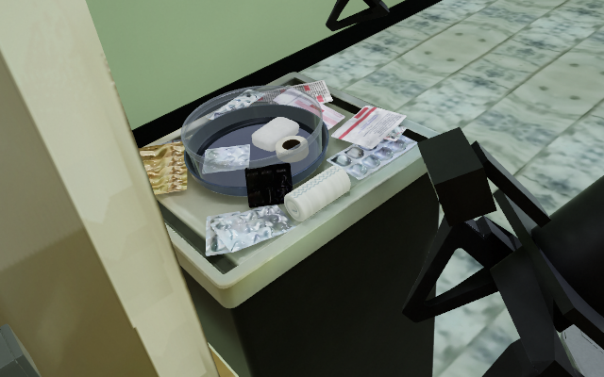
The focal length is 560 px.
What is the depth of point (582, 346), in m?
1.134
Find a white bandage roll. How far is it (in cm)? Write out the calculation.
Location: (329, 191)
Opposite edges: (287, 212), (347, 174)
Apparent size = √((347 - 287)² + (212 - 174)²) = 71 px
True size ≈ 8.5 cm
Depth = focal length × true size / apparent size = 560 × 8.5 / 71 = 67.0 cm
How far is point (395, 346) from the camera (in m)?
0.947
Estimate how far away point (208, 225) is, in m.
0.683
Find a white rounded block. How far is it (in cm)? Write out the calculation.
Location: (272, 128)
Opposite edges: (256, 146), (292, 120)
Apparent size = √((292 - 256)² + (146 - 120)²) = 44 px
True size ≈ 6.6 cm
Depth = focal length × true size / apparent size = 560 × 6.6 / 44 = 84.0 cm
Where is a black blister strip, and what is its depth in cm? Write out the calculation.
Location: (262, 185)
Opposite edges: (246, 188), (292, 182)
Apparent size = √((292 - 246)² + (188 - 182)²) = 46 px
True size ≈ 5.7 cm
Depth = focal length × true size / apparent size = 560 × 5.7 / 46 = 69.4 cm
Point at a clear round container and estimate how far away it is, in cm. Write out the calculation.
Location: (203, 129)
Opposite edges: (185, 151), (322, 117)
Apparent size = √((322 - 185)² + (151 - 117)²) = 141 px
True size ≈ 19.4 cm
Depth = focal length × true size / apparent size = 560 × 19.4 / 141 = 77.0 cm
